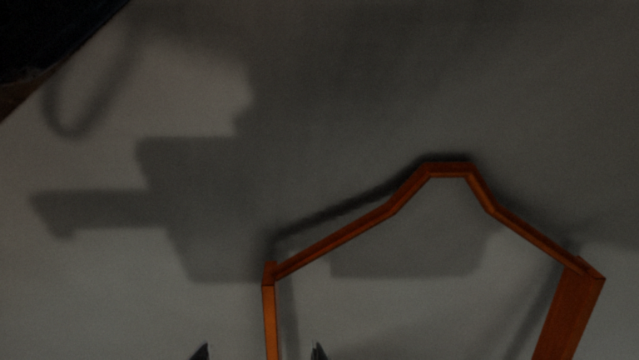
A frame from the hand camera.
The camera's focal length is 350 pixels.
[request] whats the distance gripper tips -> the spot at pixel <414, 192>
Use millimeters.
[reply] approximately 65 mm
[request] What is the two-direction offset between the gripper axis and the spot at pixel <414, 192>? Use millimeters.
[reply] right by 44 mm, then up by 46 mm
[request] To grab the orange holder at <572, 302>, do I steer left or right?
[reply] right
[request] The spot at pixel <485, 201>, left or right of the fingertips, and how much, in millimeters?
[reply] right by 64 mm
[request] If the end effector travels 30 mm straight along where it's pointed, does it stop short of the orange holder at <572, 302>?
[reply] no
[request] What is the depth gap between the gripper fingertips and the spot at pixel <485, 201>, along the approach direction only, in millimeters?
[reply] approximately 11 mm
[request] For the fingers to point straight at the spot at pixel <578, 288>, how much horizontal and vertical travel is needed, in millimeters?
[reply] right by 102 mm, then up by 11 mm
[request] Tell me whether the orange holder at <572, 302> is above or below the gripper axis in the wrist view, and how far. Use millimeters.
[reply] up by 5 mm
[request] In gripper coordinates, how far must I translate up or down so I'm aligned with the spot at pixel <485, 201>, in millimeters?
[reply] up by 43 mm
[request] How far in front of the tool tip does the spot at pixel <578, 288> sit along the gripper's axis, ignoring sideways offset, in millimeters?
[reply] approximately 14 mm
